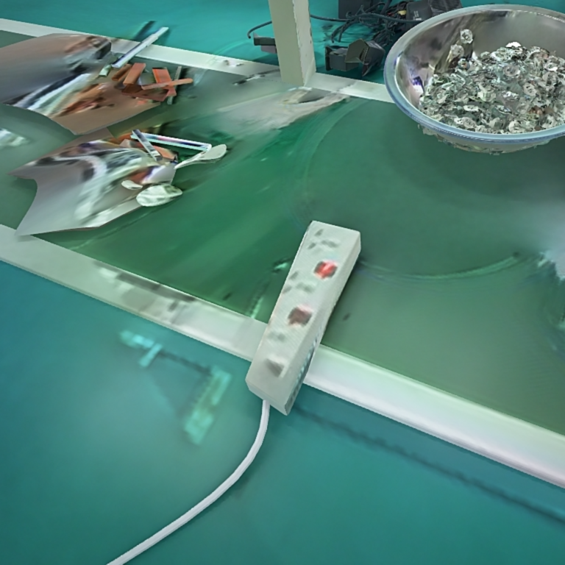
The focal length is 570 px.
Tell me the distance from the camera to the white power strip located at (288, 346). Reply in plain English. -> That's 553 mm.
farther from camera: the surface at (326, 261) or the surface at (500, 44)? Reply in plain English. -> The surface at (500, 44) sits farther back.
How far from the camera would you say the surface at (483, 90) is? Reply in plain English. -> It's 692 mm away.
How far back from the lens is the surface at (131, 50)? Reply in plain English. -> The camera is 934 mm from the surface at (131, 50).
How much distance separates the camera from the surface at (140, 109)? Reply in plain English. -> It's 843 mm away.
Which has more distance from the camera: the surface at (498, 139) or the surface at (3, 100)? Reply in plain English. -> The surface at (3, 100) sits farther back.
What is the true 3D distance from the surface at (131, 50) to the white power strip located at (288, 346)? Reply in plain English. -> About 635 mm, straight-line.
